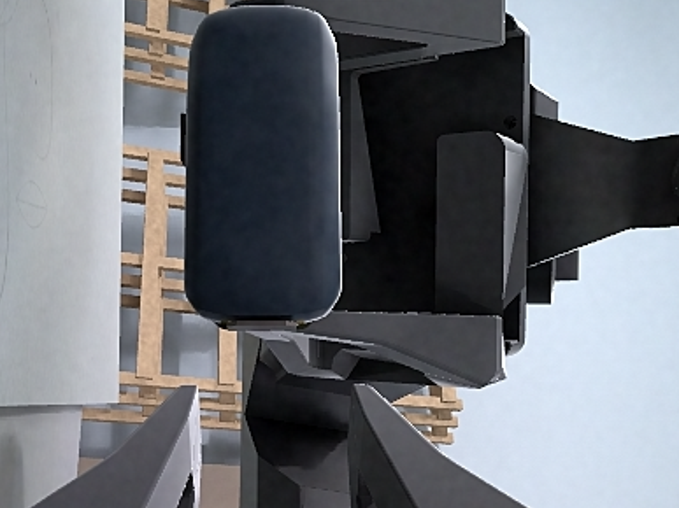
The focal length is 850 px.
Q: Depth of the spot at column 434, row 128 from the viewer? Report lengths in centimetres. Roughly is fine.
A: 28
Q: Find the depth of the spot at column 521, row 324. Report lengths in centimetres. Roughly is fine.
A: 26
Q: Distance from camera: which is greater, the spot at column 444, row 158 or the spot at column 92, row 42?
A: spot at column 92, row 42
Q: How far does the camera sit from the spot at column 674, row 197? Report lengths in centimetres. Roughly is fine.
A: 24
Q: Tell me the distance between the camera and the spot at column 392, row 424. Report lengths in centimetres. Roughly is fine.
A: 11
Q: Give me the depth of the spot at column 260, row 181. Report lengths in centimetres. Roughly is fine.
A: 16
